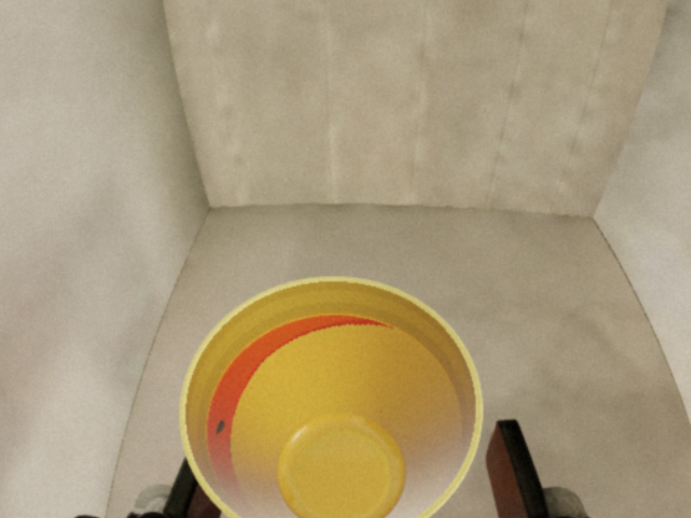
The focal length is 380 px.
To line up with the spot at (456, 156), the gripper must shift right.
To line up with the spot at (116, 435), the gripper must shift left.
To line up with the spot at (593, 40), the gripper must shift right.
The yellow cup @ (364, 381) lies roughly 2 cm from the fingertips.
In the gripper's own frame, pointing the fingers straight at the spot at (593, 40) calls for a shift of 16 cm right and 16 cm up.
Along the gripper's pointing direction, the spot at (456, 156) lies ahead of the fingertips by 20 cm.
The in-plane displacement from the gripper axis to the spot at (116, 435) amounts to 13 cm left and 5 cm down.
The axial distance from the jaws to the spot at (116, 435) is 2 cm.
